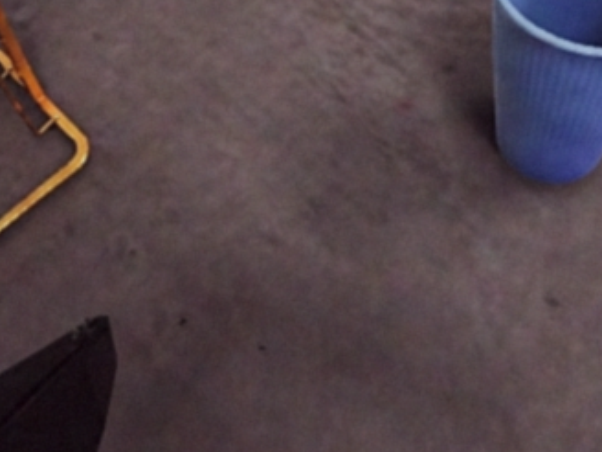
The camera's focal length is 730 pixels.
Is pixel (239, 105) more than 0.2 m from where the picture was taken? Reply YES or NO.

YES

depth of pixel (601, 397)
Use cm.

28.8 cm

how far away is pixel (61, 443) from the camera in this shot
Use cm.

10.7 cm

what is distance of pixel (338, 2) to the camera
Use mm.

425 mm

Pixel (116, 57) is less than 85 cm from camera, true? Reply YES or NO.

YES

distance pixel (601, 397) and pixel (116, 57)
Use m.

0.324 m

